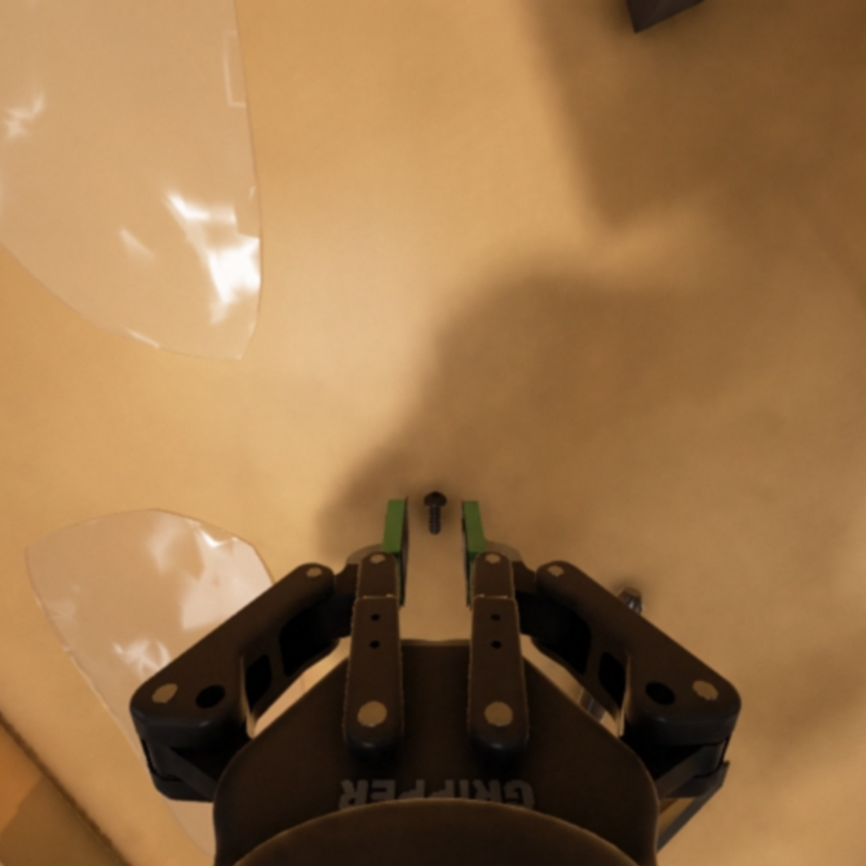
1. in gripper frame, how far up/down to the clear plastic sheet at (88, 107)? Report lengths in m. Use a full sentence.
The gripper's vertical error to the clear plastic sheet at (88, 107), expressed in its own frame, is 0.148 metres up.
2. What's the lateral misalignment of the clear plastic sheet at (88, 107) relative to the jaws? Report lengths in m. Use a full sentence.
To be in line with the clear plastic sheet at (88, 107), the fingertips should slide 0.116 metres left.
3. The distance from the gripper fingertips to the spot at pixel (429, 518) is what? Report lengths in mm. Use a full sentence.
Measured at the fingertips, my distance to the spot at pixel (429, 518) is 16 millimetres.
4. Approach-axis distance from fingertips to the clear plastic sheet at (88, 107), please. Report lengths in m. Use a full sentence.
The along-axis distance from the fingertips to the clear plastic sheet at (88, 107) works out to 0.021 metres.
